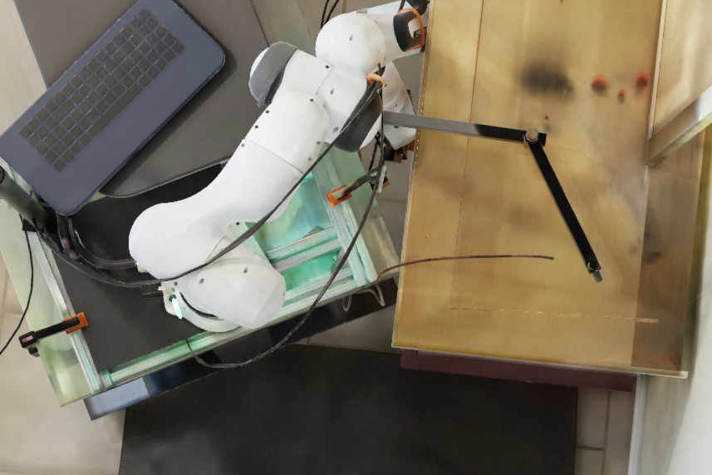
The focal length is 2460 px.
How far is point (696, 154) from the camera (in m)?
4.07
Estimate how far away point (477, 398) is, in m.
4.82
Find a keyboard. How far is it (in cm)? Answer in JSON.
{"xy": [128, 101], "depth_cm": 392.5}
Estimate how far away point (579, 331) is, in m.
4.01
